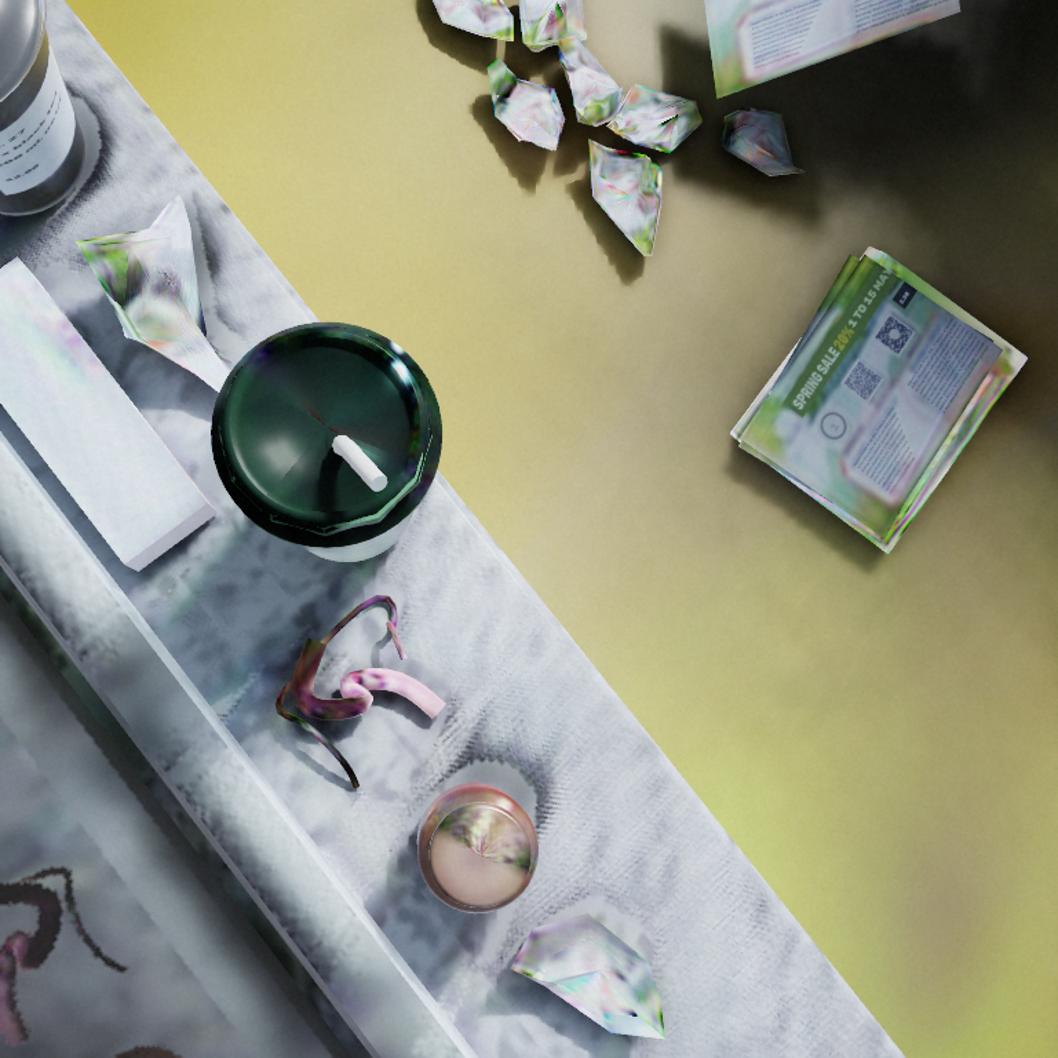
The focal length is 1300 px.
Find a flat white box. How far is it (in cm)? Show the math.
Position in the image: (86, 449)
Opposite edges: (35, 447), (117, 384)
Apparent size = √((117 − 35)² + (447 − 384)²) = 103 px
Physical size ≈ 4.3 cm
Depth = focal length × physical size / apparent size = 1300 × 4.3 / 103 = 54.3 cm
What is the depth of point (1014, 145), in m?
0.819
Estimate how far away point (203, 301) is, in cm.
58.5
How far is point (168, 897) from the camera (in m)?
0.422
